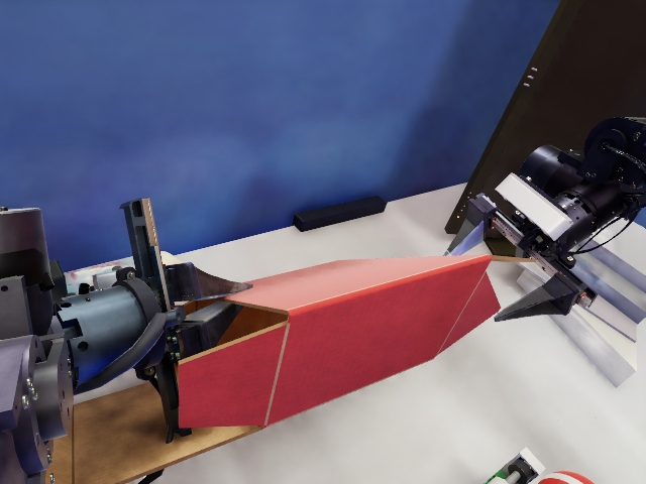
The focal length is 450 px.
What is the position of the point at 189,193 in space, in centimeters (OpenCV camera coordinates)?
(-17.4, -6.4, 59.1)

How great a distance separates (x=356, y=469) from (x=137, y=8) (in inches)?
19.48

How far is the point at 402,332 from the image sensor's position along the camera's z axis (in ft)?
1.087

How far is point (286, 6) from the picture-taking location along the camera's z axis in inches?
19.22

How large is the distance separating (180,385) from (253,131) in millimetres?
397

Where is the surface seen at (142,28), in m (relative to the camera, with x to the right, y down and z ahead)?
(-0.168, -0.199, 0.424)

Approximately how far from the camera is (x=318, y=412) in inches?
20.01

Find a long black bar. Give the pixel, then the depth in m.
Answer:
[316, 221], 0.738 m

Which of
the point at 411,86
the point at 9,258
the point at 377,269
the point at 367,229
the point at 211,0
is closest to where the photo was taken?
the point at 9,258

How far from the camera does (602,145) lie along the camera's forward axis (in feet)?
1.551

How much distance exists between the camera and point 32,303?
0.245 meters

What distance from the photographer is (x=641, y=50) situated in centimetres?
61.1

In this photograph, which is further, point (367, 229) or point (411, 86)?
point (367, 229)

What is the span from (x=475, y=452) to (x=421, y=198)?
1.659ft

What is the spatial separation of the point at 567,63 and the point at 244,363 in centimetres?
59.4

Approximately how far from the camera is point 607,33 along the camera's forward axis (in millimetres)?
586

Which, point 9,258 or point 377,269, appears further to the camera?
point 377,269

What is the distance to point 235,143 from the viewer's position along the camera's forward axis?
57.8 centimetres
